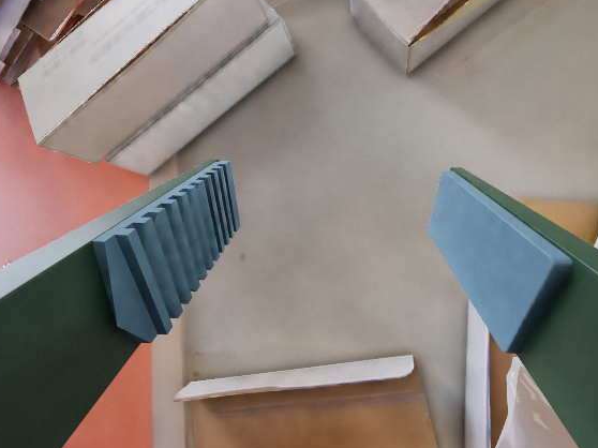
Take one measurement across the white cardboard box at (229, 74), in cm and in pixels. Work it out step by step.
True size ≈ 21.9 cm
Edges: (140, 173), (281, 17)
Size in pixels = √((281 - 140)² + (173 - 17)²) = 210 px
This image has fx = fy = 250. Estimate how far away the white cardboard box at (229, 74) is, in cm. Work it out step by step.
Depth = focal length · true size / size in pixels = 250 · 21.9 / 210 = 26.1 cm
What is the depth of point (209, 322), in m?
0.252
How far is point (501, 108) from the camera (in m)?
0.224
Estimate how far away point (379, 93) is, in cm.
24.9
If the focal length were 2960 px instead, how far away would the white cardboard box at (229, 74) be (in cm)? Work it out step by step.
Depth = focal length · true size / size in pixels = 2960 · 21.9 / 210 = 308.7 cm
